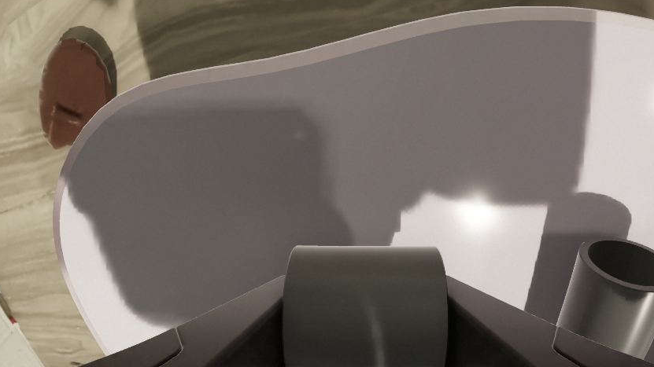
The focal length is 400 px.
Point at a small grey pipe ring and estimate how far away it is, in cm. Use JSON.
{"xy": [371, 297], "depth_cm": 6.6}
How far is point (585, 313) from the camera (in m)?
0.091
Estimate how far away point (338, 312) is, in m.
0.065
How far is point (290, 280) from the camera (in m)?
0.068
